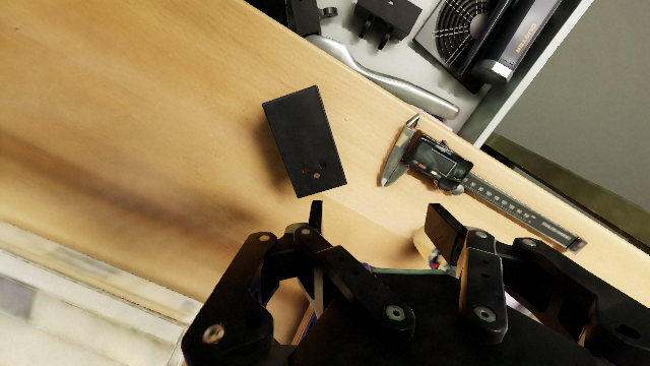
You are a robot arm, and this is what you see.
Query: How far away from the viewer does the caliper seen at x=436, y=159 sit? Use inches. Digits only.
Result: 9.0
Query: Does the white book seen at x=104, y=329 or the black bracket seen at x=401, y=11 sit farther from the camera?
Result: black bracket
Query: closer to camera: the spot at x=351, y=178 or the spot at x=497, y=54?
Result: spot at x=351, y=178
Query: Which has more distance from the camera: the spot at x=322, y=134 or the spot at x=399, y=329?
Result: spot at x=322, y=134
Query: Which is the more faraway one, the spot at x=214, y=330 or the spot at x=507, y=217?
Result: spot at x=507, y=217
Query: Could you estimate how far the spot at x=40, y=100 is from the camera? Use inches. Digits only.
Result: 9.1
